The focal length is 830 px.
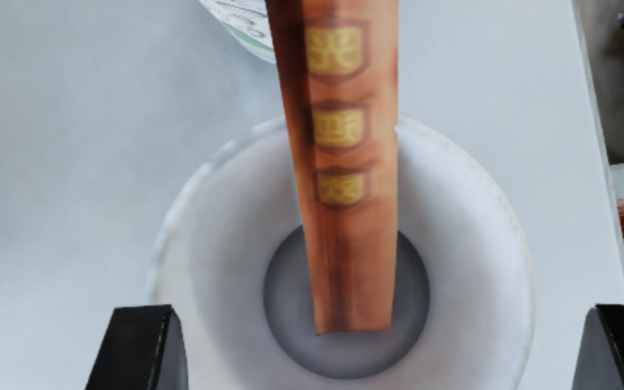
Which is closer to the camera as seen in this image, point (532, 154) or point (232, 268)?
point (232, 268)

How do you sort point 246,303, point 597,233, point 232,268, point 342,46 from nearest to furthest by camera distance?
point 342,46 < point 232,268 < point 246,303 < point 597,233

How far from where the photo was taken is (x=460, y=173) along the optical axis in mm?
197

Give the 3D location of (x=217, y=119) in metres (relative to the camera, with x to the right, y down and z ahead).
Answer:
(-0.035, -0.028, 0.315)

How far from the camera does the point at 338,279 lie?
10.07 inches

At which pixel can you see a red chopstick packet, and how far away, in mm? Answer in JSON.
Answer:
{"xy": [325, 98], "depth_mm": 180}

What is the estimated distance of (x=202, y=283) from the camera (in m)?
0.225

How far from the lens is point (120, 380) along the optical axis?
0.273 ft

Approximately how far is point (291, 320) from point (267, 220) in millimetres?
50

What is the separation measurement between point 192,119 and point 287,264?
0.066m

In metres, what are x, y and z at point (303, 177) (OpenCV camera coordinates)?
(-0.002, -0.004, 0.204)

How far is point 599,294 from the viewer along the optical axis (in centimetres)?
30.0

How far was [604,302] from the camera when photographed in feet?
0.982

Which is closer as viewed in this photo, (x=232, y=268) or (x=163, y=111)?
(x=232, y=268)

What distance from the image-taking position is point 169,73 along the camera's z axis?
31.8 cm

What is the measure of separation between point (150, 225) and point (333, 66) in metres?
0.160

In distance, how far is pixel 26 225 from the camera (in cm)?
31.4

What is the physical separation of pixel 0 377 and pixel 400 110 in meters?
0.177
